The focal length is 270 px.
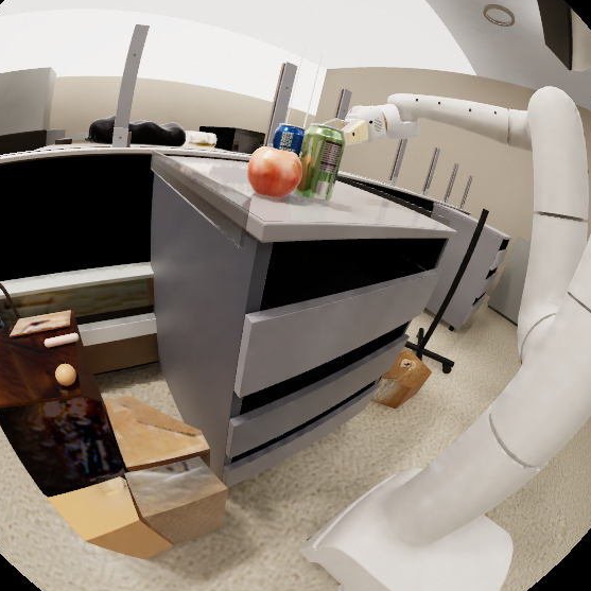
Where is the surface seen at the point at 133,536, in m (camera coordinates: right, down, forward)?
(-0.274, 0.431, 0.283)

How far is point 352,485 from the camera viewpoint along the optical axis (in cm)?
81.2

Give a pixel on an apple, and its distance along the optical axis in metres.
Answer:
[265,179], 0.334 metres

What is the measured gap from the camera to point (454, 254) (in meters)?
1.809

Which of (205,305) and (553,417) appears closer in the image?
(553,417)

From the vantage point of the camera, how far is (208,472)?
37.8cm

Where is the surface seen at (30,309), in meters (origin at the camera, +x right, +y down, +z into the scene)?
(-0.802, 0.059, 0.545)

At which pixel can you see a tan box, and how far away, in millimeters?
[88, 516], 229 millimeters

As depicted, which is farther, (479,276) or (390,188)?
(479,276)

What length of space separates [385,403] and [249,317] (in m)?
1.103

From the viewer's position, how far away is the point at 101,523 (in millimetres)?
230

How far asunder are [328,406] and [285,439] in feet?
0.484

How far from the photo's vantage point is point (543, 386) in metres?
0.231

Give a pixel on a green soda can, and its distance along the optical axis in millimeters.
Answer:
[320,168], 367 millimeters

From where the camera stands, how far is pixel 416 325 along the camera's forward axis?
1913 mm

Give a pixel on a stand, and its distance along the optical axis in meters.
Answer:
[448, 368], 1.453 meters

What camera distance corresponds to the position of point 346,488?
797 millimetres

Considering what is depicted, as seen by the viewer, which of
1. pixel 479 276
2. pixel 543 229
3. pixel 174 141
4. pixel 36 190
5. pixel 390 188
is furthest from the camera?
pixel 479 276

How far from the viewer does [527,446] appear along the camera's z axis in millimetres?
231

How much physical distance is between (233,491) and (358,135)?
1.043 m

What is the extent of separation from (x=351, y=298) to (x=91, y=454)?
524 mm
